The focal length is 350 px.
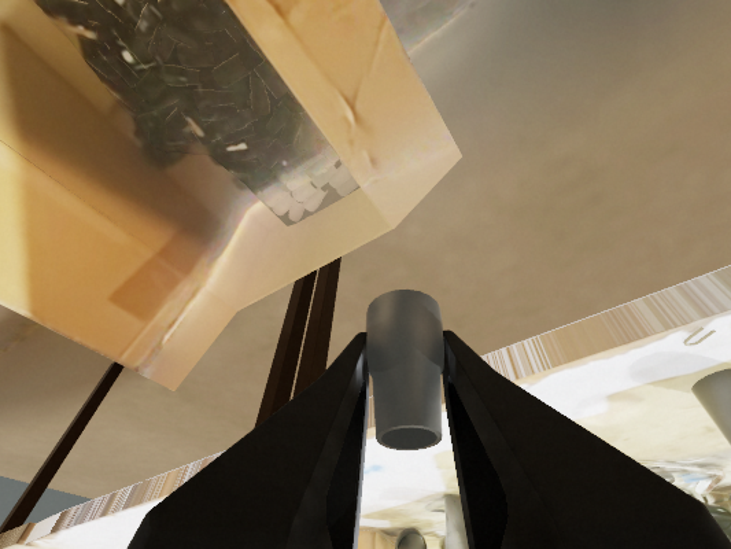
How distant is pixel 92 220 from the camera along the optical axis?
16.60 inches

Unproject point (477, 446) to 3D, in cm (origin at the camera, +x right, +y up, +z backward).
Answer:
(3.0, -4.6, -9.1)

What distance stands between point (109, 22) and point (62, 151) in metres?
0.174

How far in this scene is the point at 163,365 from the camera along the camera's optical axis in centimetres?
45.4

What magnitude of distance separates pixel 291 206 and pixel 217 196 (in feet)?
0.402

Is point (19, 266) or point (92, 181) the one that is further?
point (92, 181)

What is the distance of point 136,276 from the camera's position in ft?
1.463

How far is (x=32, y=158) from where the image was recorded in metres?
0.389

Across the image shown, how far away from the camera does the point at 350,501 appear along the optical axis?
0.087 meters

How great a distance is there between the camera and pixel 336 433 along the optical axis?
6.5cm

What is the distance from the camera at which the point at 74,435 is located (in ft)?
4.317

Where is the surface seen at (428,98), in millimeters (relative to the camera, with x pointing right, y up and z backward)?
(56, 155, -302)

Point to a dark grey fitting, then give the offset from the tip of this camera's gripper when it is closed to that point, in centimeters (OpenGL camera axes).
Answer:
(399, 367), offset (-0.4, -0.2, 2.0)

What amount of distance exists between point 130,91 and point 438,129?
43.2cm

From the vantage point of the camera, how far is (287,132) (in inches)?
19.84

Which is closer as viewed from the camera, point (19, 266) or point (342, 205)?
point (19, 266)

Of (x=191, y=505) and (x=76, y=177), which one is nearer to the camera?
(x=191, y=505)

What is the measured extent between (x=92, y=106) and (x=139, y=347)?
0.317 meters
